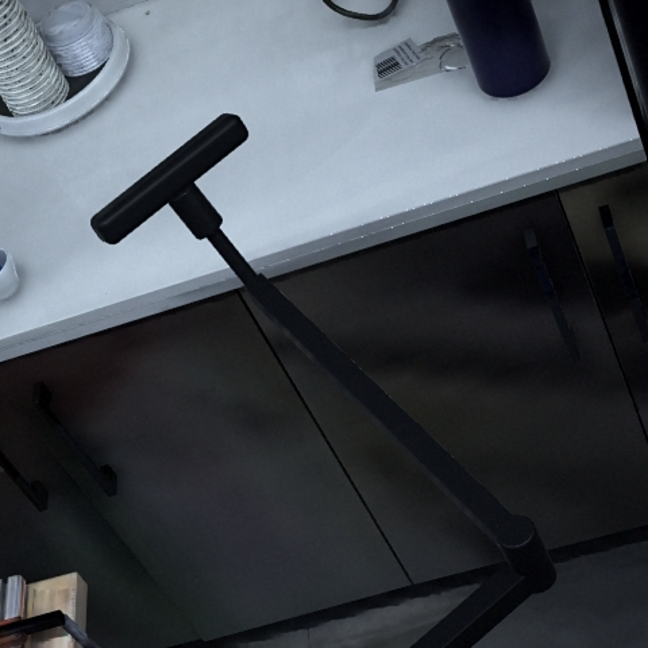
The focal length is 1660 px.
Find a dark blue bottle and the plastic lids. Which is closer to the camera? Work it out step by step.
Dark blue bottle: pixel (489, 24), depth ≈ 188.9 cm
Plastic lids: pixel (56, 29), depth ≈ 229.5 cm
Compare the depths: 188.9 < 229.5
Answer: dark blue bottle
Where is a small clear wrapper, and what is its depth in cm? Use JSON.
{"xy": [420, 62], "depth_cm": 205.8}
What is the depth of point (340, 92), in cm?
210.2
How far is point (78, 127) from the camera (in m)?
2.271
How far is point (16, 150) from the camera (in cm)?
229.3
